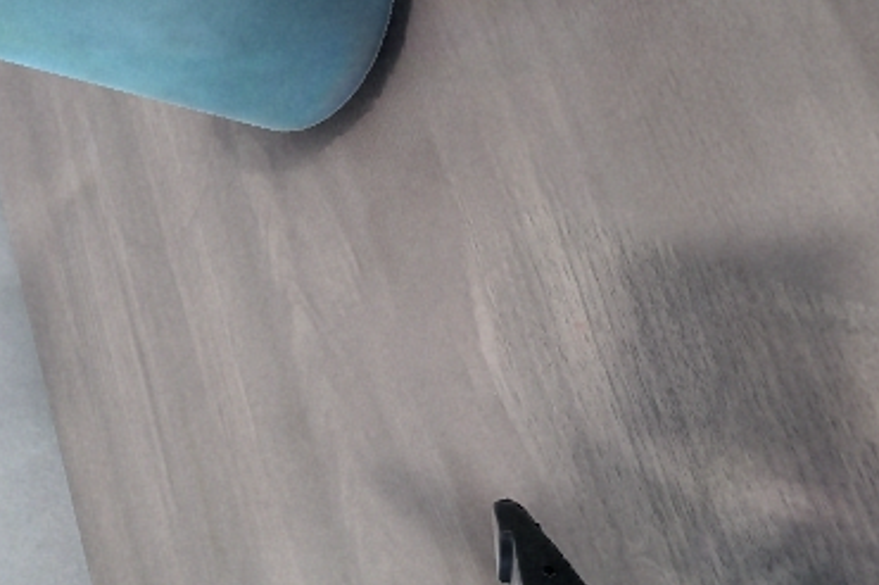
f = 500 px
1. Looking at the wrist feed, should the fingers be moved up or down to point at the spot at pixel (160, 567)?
down
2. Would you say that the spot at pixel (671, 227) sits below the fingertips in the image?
No
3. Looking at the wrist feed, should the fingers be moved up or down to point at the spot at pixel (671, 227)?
up
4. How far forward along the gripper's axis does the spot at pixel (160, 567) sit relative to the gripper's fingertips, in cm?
15.2
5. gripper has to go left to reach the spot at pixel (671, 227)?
No
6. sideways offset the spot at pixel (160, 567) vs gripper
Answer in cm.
left 16.2
